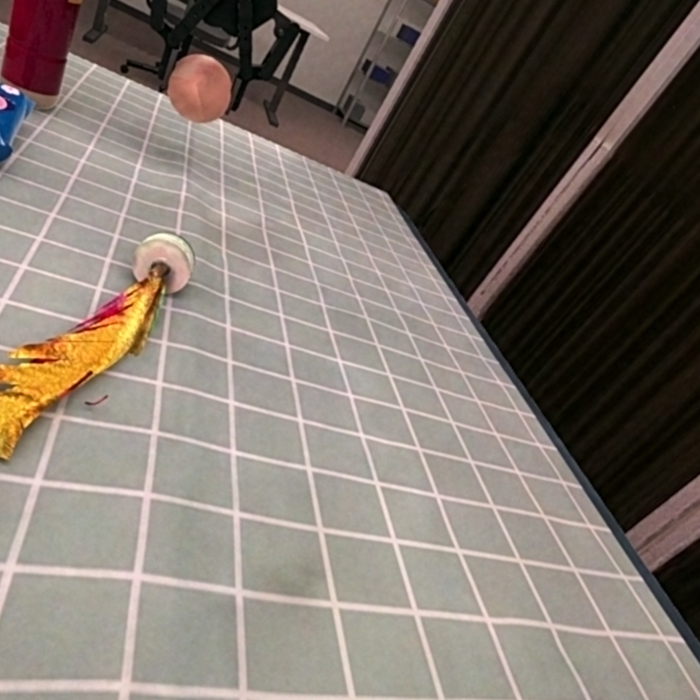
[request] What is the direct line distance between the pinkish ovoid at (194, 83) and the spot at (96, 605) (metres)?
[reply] 0.429
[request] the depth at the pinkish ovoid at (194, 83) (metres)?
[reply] 0.459
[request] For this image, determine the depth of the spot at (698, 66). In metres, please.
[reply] 0.772
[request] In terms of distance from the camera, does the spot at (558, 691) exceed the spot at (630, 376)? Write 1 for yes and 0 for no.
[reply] 0
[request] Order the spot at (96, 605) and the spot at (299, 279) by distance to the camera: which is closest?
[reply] spot at (96, 605)
